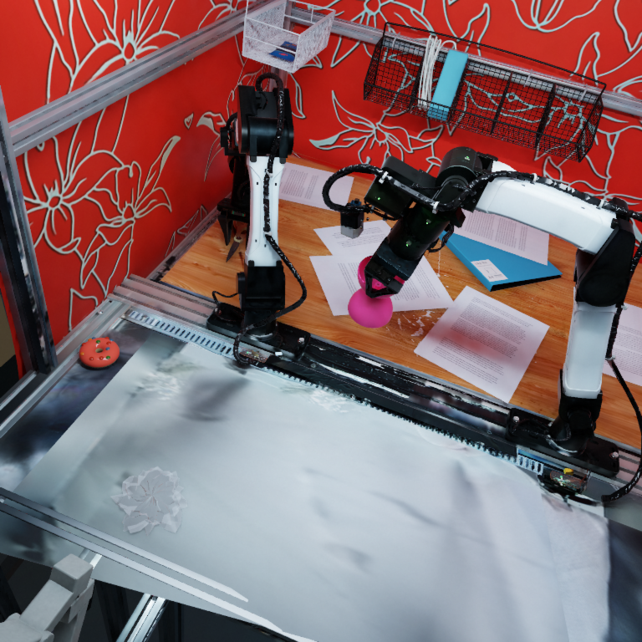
What depth would a depth sensor at the camera report for the white paper sheet seen at [493, 351]?
Answer:
around 124 centimeters
Which is nearer to us in this shot, the white wire basket seen at [318, 37] or the crumpled plastic film seen at [145, 497]?
Answer:
the crumpled plastic film
Report the point-to-point distance between the white wire basket seen at [318, 37] and the red spotted toy seen at [88, 352].
Answer:
around 92 centimeters
Depth check: is the red spotted toy seen at [88, 352] in front of the black wire basket seen at [552, 96] from the camera's point of view? (yes/no)
Answer:
yes
What distance separates the black wire basket seen at [552, 96] from the white paper sheet seen at [493, 351]?
Answer:
around 63 centimeters
What's the camera depth reading for pixel [574, 435]?
Answer:
around 101 centimeters
Work out how far the blue folder seen at [514, 270] is from the camera's viewpoint.
Answer:
around 145 centimeters
What distance is pixel [377, 152] from the camera at?
Answer:
around 170 centimeters
